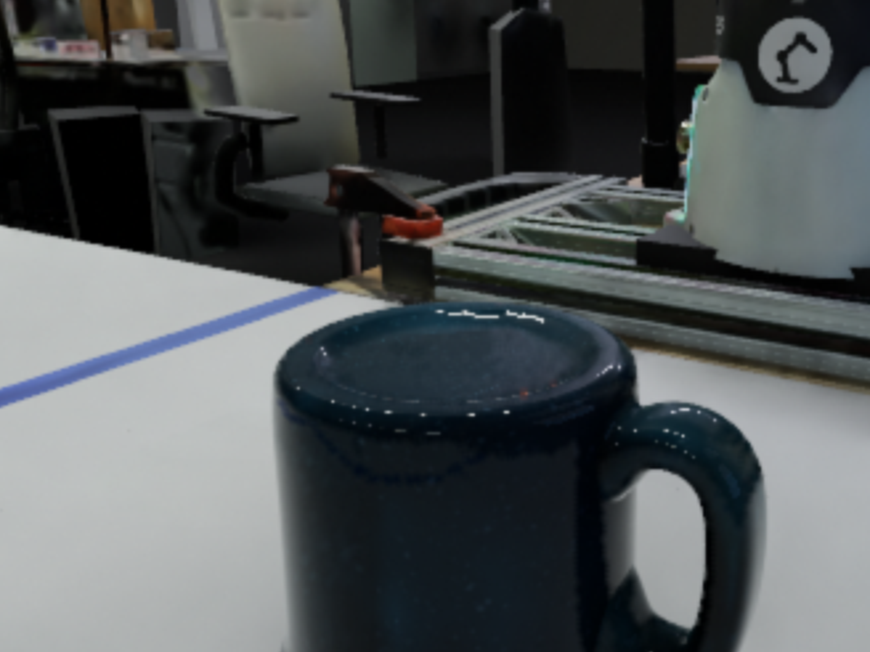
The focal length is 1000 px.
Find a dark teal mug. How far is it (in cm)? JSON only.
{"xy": [473, 595], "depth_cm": 23.0}
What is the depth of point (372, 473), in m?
0.22
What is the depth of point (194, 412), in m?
0.46
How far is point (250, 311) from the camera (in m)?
0.61
